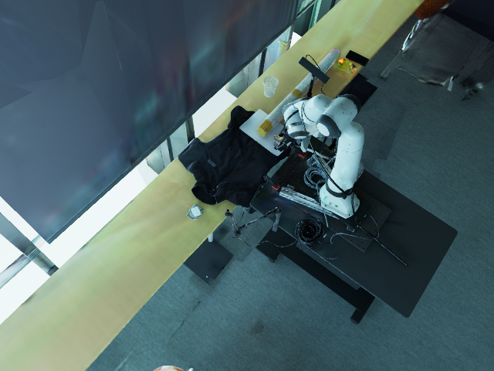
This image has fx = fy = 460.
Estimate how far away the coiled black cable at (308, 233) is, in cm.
252.1
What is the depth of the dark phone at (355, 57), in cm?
311.5
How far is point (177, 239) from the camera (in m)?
2.45
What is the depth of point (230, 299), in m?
3.02
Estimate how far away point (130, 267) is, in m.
2.37
